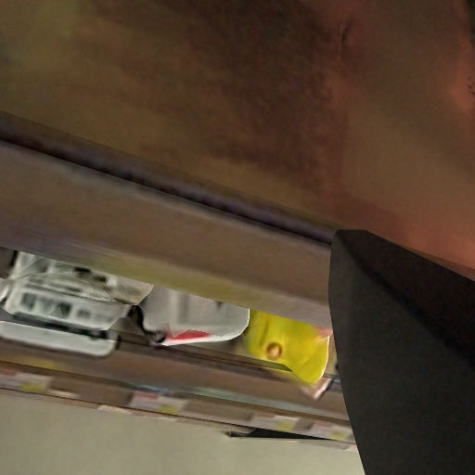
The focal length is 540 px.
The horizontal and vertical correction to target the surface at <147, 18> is 1.9 cm left and 2.3 cm up.
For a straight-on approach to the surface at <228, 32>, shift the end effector 0.9 cm right and 1.7 cm up.
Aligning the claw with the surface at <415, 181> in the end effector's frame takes 8.4 cm right and 3.9 cm down.
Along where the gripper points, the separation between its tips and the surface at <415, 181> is 14.4 cm.
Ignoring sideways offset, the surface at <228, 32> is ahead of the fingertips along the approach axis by 14.9 cm.
